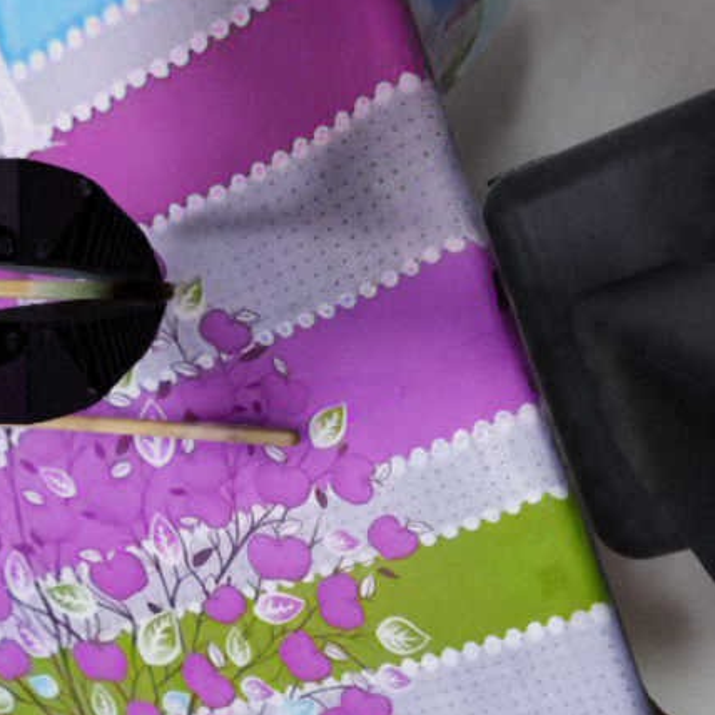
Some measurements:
**Question:** I need to know which of the surface at (254,211) and the surface at (37,370) is farther from the camera.
1: the surface at (37,370)
2: the surface at (254,211)
**Answer:** 2

**Question:** How far is the wooden chopstick at (49,288) from where the picture was taken?
1: 9.9 cm
2: 18.4 cm
3: 5.3 cm
4: 2.9 cm
**Answer:** 2

**Question:** Would the surface at (456,303) be more than 8 cm from the camera in this shot?
1: No
2: Yes
**Answer:** 2

**Question:** I'm trying to figure out if the surface at (251,496) or the surface at (341,99) is closer to the camera. Which?
1: the surface at (251,496)
2: the surface at (341,99)
**Answer:** 2

**Question:** I want to know how far the surface at (386,431) is from the camera.
1: 42.2 cm
2: 85.3 cm
3: 20.9 cm
4: 172.4 cm
**Answer:** 3

